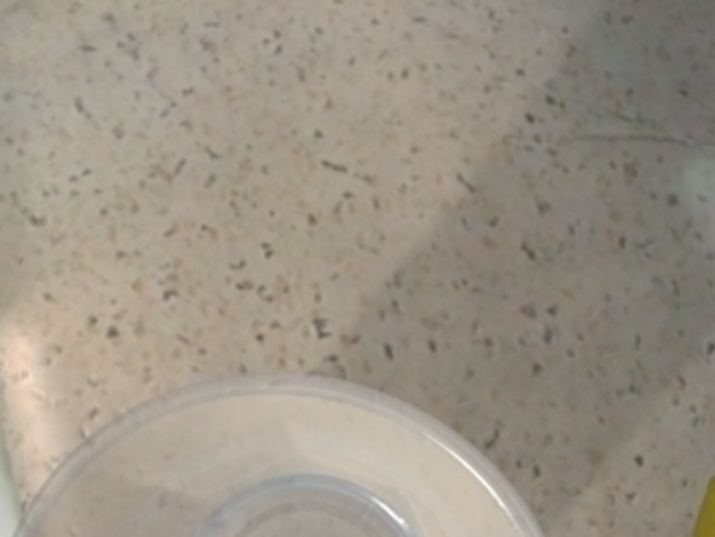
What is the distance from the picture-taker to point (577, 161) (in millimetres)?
225

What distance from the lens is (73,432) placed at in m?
0.206

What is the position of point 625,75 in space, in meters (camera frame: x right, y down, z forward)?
(0.076, -0.055, 0.231)

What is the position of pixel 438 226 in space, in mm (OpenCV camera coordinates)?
(21, -11, 220)

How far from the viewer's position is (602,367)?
0.690ft

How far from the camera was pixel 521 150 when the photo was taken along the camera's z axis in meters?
0.225

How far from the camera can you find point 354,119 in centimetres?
22.7

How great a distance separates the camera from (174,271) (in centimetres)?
21.7

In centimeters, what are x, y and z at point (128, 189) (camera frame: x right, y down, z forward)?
(-6.1, -2.1, 22.2)

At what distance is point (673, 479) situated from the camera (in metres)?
0.203

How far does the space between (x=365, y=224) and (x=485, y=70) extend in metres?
0.056

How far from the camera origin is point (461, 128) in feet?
0.744

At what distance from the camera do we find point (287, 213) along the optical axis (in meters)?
0.221
